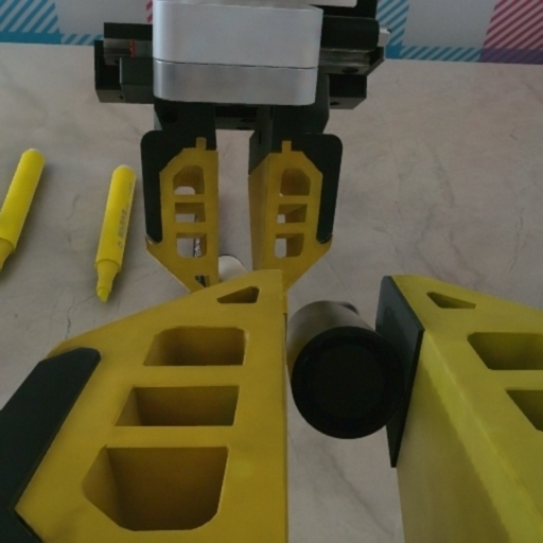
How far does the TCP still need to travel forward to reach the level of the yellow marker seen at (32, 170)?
30.3 cm

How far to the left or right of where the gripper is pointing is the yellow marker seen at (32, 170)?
17.1 cm left

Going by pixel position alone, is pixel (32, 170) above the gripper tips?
yes

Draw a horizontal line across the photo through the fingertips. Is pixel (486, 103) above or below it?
above

